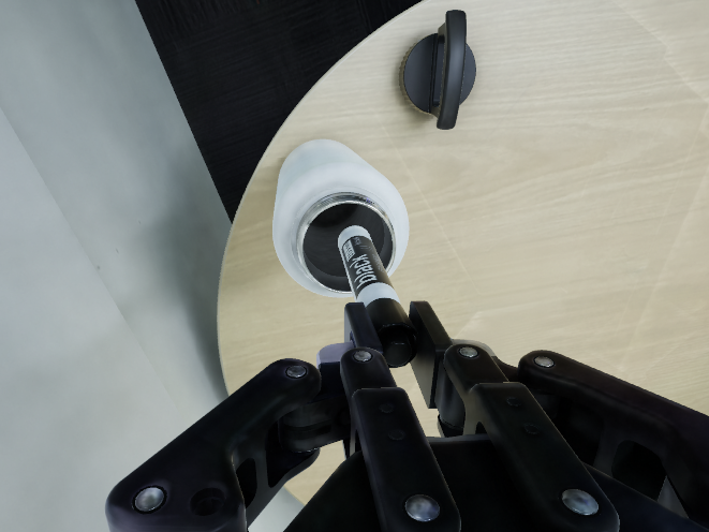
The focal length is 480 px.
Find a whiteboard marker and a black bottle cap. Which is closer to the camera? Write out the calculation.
Whiteboard marker: at (359, 271), depth ≈ 20.5 cm
Black bottle cap: at (443, 83), depth ≈ 40.8 cm
Compare the depths: 20.5 < 40.8
Closer: whiteboard marker
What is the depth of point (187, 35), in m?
1.011
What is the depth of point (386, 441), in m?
0.090
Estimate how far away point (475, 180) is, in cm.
50.5
